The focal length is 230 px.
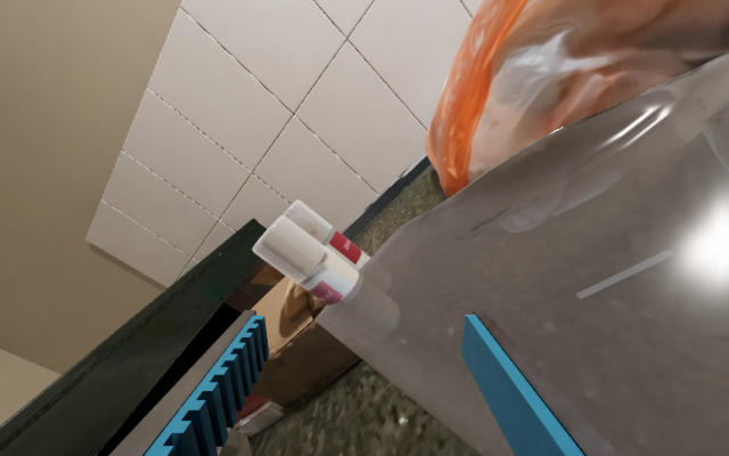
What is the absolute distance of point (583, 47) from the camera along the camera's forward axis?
177mm

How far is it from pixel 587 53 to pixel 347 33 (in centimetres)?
46.7

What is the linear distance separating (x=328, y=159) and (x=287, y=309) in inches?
16.68

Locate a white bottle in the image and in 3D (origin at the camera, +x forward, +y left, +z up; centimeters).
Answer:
(342,276), at (25.4, 2.5, -5.4)

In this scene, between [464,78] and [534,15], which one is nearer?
[534,15]

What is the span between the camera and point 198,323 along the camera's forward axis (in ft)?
1.347

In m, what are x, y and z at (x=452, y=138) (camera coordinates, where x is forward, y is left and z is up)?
(0.308, -0.120, 0.121)

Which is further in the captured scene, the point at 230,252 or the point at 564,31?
the point at 230,252

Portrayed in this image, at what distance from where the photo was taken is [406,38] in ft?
1.593

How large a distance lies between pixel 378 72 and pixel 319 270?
0.488m

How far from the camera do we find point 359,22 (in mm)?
483

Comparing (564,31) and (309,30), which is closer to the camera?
(564,31)

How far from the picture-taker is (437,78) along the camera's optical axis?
51.4 centimetres

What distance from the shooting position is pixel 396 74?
20.27 inches

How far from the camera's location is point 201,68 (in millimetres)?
530

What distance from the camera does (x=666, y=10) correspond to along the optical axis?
16.3 centimetres

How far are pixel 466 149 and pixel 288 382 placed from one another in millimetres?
385

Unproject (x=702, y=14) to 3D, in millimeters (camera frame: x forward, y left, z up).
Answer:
(160, -237, 150)
